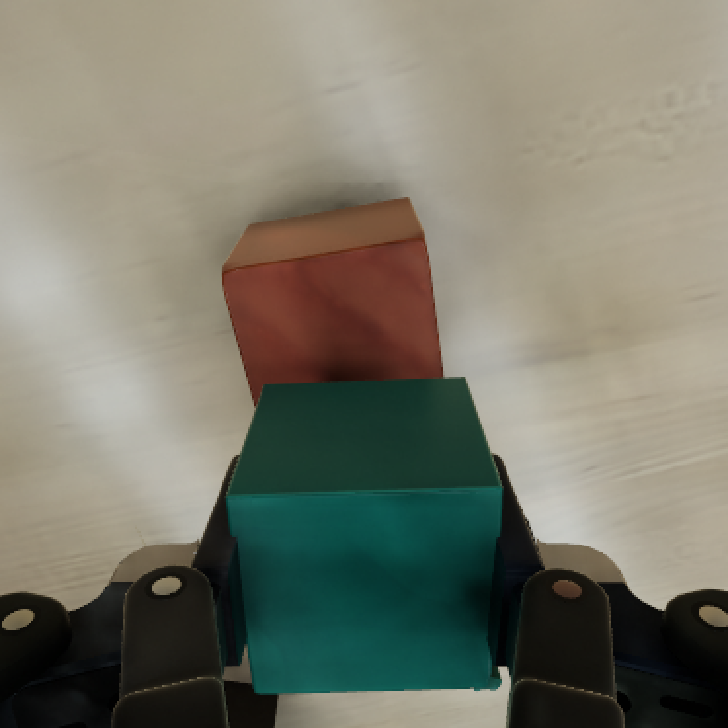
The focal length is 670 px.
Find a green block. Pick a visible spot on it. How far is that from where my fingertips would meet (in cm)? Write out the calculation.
Where the fingertips would meet: pixel (366, 490), depth ≈ 14.3 cm
Green block: pixel (412, 504), depth ≈ 10.7 cm
Forward = object depth − fingertip depth = 10.7 − 14.3 = -3.6 cm
Right of the fingertips ≈ 0.7 cm
Down from the fingertips ≈ -0.3 cm
Total distance = √(forward² + right² + down²) = √((-3.6)² + 0.7² + (-0.3)²) = 3.7 cm
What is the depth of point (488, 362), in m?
0.226
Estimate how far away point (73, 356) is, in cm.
22.2
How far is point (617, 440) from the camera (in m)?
0.241
